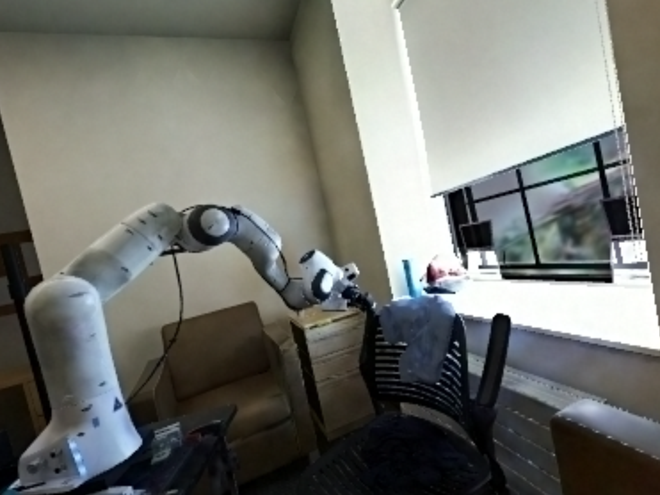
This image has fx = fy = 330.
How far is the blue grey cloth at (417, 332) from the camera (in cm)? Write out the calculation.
Real size: about 27.9 cm
Opposite edges: (415, 297), (421, 382)
Size in the image = sqrt((421 - 415)^2 + (382 - 297)^2) = 85 px
Depth = focal length * real size / size in the image = 330 * 27.9 / 85 = 108.3 cm
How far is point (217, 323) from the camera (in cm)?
212.3
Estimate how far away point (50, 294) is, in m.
0.579
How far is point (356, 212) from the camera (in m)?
2.110
